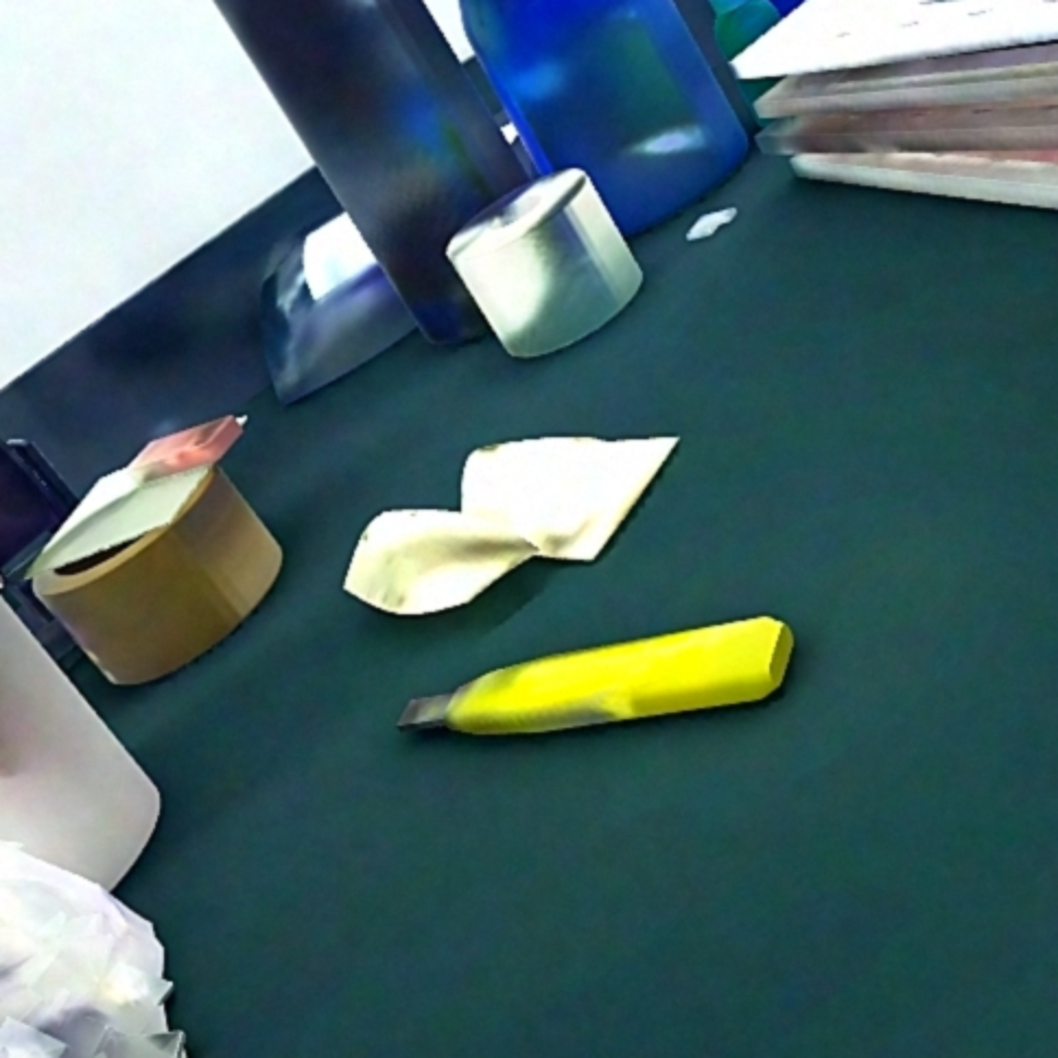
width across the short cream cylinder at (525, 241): 7cm
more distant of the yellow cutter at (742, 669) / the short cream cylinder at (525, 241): The short cream cylinder
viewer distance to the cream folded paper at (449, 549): 50cm
